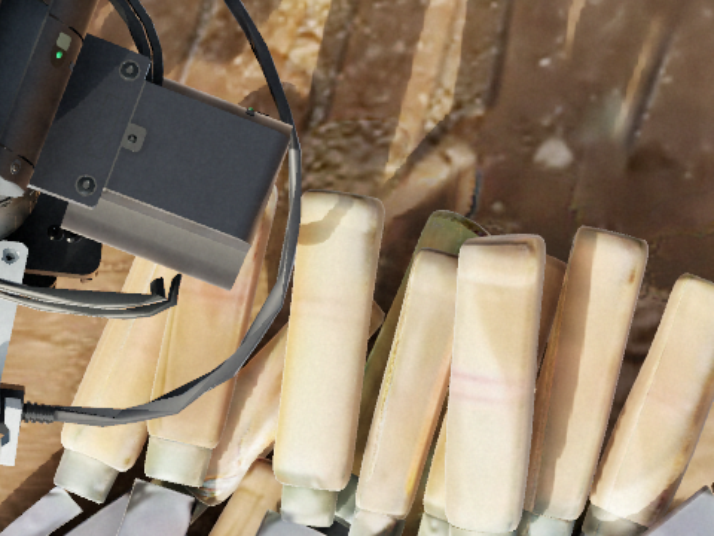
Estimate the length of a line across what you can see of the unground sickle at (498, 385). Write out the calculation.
True span ~ 2.9 cm
Edges: (450, 381), (535, 388)
Span in pixels = sqrt((535 - 450)**2 + (388 - 381)**2) = 85 px
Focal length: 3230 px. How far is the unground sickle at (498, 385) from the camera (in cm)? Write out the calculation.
Distance from the camera = focal length * true span / span in pixels = 3230 * 2.9 / 85 = 110.2 cm
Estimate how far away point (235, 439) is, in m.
1.169
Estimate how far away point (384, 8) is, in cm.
122.2
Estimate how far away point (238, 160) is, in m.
0.988
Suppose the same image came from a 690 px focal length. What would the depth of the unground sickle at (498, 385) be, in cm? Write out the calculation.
Distance from the camera = focal length * true span / span in pixels = 690 * 2.9 / 85 = 23.5 cm
